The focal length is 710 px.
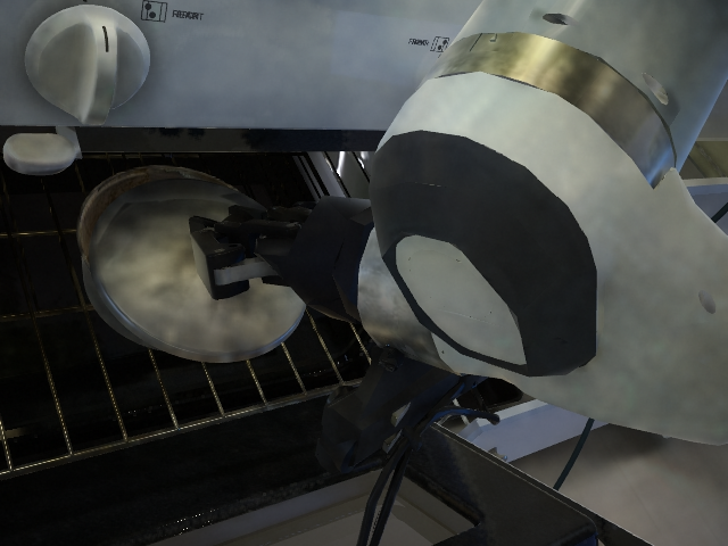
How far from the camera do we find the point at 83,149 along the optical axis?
45.4 cm

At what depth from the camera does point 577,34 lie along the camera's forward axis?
220 mm

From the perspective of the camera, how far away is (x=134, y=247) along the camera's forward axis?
48.5 centimetres

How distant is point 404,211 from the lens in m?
0.224

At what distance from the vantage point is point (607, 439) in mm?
1584

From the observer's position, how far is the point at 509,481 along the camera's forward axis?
27.05 inches

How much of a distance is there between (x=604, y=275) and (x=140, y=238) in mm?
355

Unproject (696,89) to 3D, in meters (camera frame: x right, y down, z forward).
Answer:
(0.109, -0.060, 0.233)

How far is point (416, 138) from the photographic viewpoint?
21.9cm

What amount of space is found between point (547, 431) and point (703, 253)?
993 mm

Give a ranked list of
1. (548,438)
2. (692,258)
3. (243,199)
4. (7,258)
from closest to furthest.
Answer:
(692,258) < (243,199) < (7,258) < (548,438)

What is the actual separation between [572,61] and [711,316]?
0.311ft

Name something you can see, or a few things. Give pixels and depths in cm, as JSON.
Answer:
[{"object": "stove knob", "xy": [83, 57], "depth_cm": 33.6}, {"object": "oven rack", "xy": [6, 473], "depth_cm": 46.3}]

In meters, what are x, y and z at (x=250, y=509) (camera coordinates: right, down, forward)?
(-0.102, 0.213, 0.641)

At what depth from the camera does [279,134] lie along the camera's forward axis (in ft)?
1.719

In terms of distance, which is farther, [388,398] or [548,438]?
[548,438]

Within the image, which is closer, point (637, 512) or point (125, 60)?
point (125, 60)

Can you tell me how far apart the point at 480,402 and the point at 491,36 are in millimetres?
301
